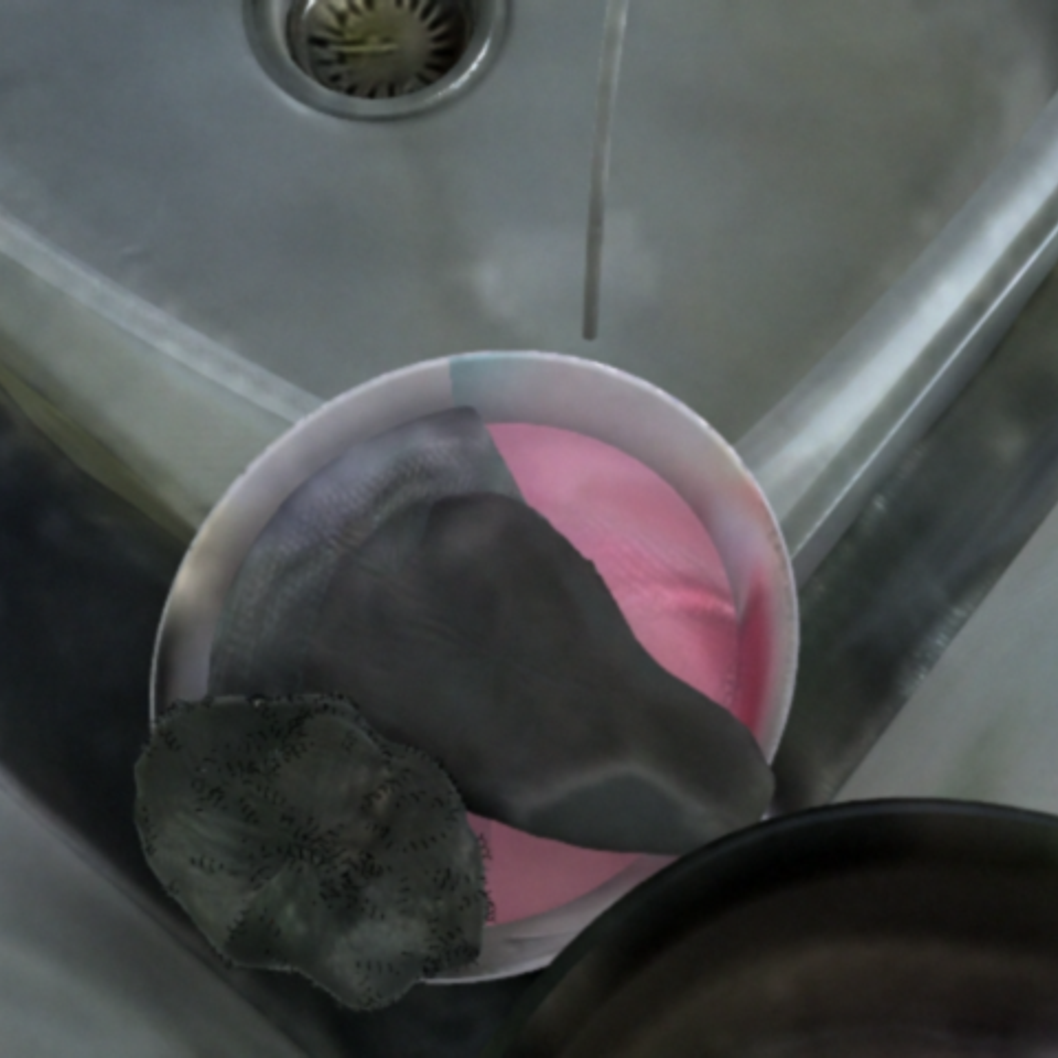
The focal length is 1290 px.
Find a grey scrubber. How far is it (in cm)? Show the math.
Location: (243, 779)
Opposite edges: (145, 858), (487, 847)
Span in pixels = sqrt((487 - 145)**2 + (858 - 847)**2) = 342 px
Physical span ~ 5.7 cm
Depth = focal length * physical span / span in pixels = 1290 * 5.7 / 342 = 21.5 cm
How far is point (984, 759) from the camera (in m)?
0.212
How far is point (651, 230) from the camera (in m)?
0.547
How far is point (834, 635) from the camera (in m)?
0.320
